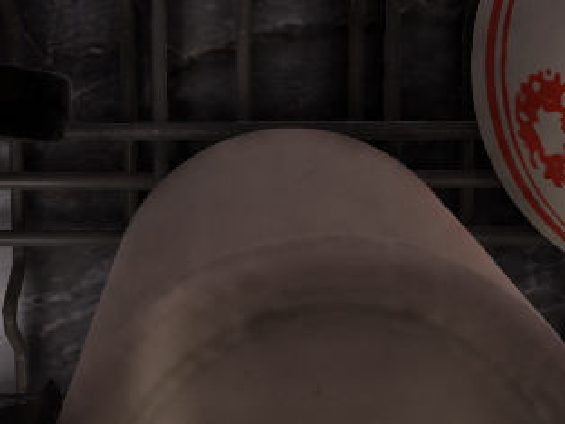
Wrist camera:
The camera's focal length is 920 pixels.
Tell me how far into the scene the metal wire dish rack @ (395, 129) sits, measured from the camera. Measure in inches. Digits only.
9.0
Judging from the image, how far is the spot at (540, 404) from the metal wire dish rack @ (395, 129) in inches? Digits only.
5.5
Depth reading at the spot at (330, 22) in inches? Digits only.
9.5
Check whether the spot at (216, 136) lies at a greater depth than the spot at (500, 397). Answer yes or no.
Yes
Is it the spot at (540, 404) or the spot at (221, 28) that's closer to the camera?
spot at (540, 404)
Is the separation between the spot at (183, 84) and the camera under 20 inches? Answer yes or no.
Yes
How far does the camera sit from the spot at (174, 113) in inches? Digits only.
9.5
